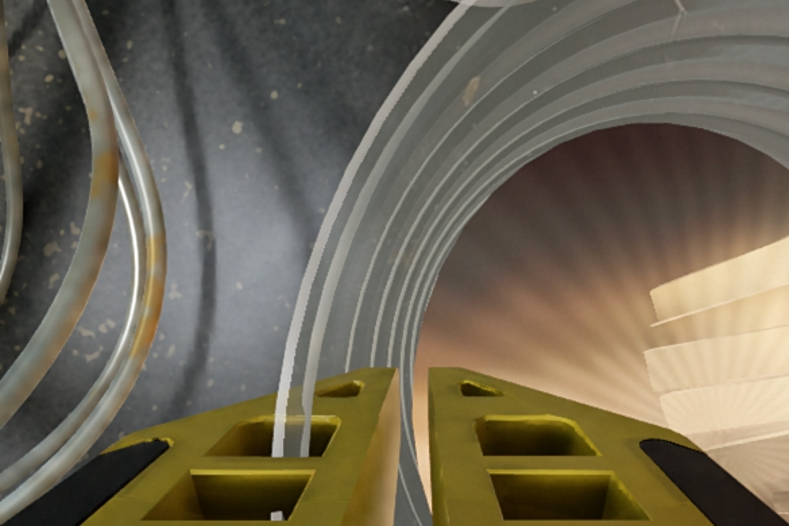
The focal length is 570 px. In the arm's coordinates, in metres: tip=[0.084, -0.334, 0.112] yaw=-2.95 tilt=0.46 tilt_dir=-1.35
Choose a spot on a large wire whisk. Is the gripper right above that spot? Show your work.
Large wire whisk: pixel (72, 12)
Spot straight below the gripper: (420, 359)
Offset right in the image ≈ -0.090 m
Offset up in the image ≈ 0.083 m
Image right, in the arm's axes = (cos(yaw), sin(yaw)) = (cos(-2.95), sin(-2.95)) = (-0.982, -0.190)
Image up, in the arm's axes = (-sin(yaw), cos(yaw)) = (0.190, -0.982)
Move = offset right × image right + offset up × image up = -0.090 × (-0.982, -0.190) + 0.083 × (0.190, -0.982) = (0.104, -0.064) m
Target = tip + move = (0.084, -0.334) + (0.104, -0.064) = (0.188, -0.398) m
Length of the move = √(0.104² + (-0.064)²) = 0.122 m
Lined up (within 0.02 m)? 0.122 ≥ 0.02, so no
